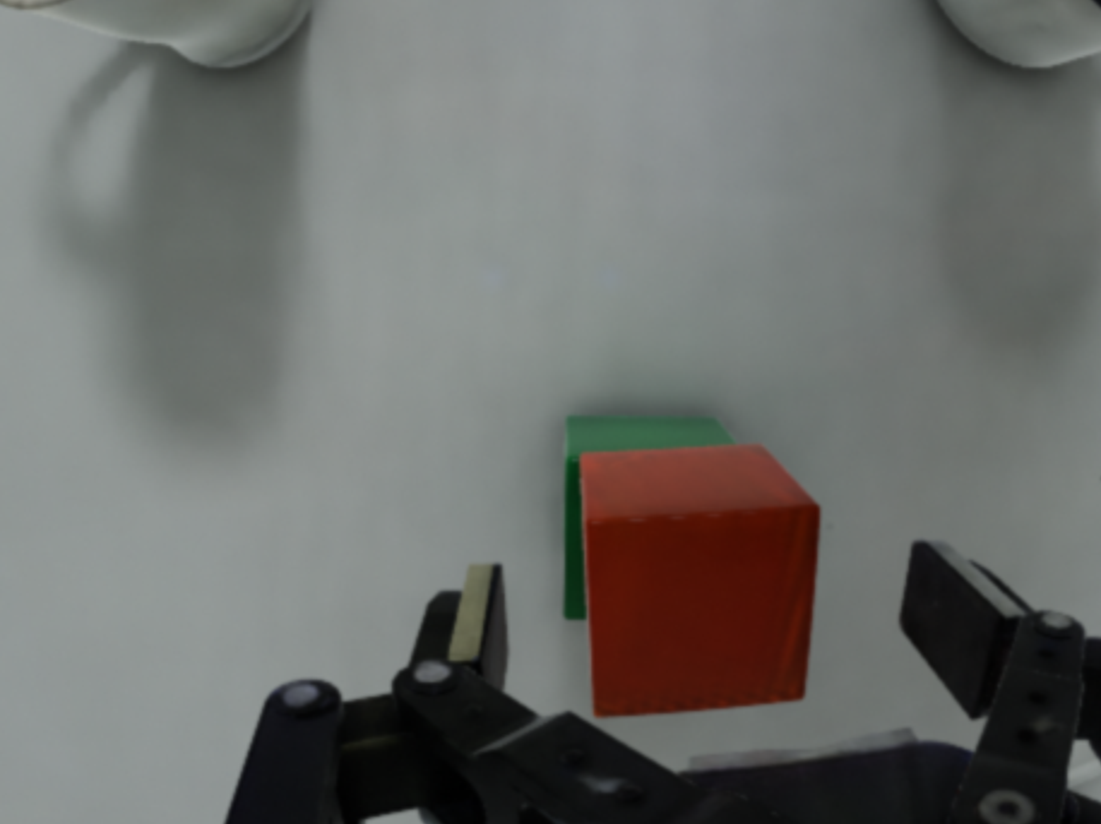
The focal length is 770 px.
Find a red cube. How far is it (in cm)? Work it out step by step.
Pixel: (674, 529)
Endpoints: (586, 585), (817, 573)
Size in pixels = sqrt((817 - 586)^2 + (585 - 573)^2) = 231 px
Physical size: about 4.9 cm
Depth = focal length * physical size / size in pixels = 770 * 4.9 / 231 = 16.3 cm
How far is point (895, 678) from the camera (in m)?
0.273
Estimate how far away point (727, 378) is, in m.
0.248
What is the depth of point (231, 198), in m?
0.235
